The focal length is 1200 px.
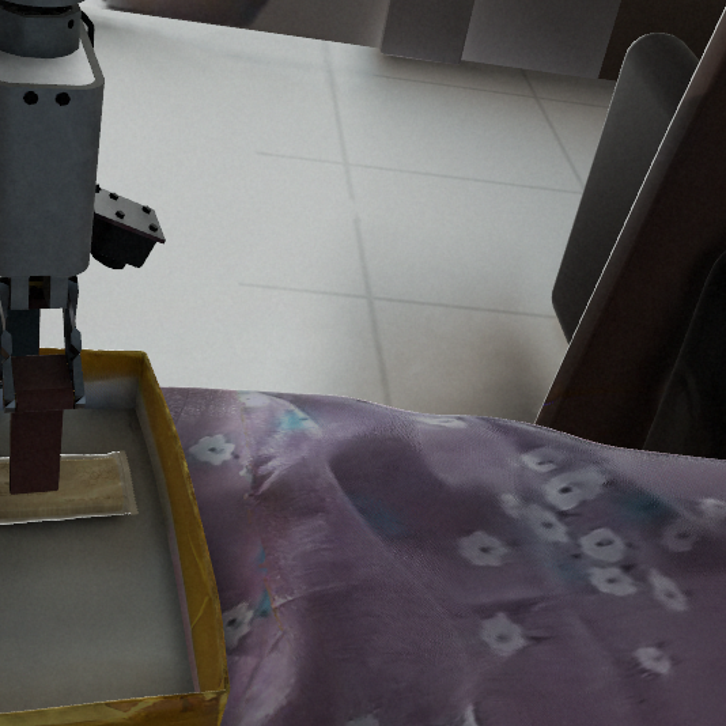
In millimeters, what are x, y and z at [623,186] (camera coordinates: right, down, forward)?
(447, -303, 2069)

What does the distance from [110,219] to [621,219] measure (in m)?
1.664

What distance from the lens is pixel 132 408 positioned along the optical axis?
667 mm

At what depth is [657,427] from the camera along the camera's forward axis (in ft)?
5.563

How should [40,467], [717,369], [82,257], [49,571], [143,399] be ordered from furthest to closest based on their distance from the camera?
[717,369] → [143,399] → [49,571] → [40,467] → [82,257]

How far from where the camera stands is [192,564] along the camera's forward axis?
0.556 meters

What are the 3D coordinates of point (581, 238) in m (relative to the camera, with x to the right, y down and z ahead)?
(0.408, -0.233, 2.252)

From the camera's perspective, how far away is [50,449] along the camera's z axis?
52.3 cm

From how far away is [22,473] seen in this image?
52.7 cm

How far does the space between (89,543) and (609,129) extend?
5.747 feet

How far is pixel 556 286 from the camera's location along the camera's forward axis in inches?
93.09

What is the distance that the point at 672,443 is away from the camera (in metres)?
1.645

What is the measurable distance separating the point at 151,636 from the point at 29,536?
0.083 meters

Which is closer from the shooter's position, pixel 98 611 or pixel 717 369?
pixel 98 611

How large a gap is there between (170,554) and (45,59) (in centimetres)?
25.2

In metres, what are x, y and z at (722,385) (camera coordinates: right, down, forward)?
(0.459, 0.029, 1.535)

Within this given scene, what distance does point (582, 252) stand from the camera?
2.238 metres

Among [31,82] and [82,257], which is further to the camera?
[82,257]

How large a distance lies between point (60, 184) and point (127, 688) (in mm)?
221

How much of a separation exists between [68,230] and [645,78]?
5.640 ft

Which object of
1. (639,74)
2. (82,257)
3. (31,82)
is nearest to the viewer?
(31,82)

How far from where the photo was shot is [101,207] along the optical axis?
0.504m
